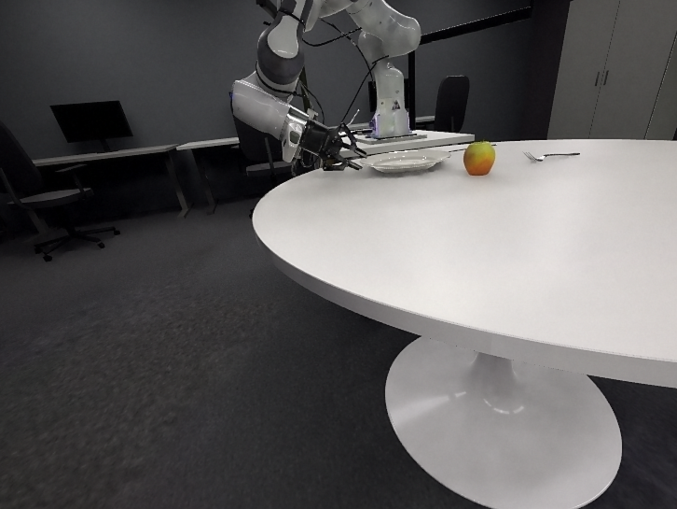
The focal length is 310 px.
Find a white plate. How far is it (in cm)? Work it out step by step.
Position in the image: (386, 162)
Edges: (359, 161), (441, 161)
Size in pixels = 441 - 359 = 82 px
Real size ~ 23.2 cm
Distance from the camera = focal length * real size / size in pixels = 310 * 23.2 / 82 = 87.7 cm
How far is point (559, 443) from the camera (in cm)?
85.4
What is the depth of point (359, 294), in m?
0.297
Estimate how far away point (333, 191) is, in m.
0.689
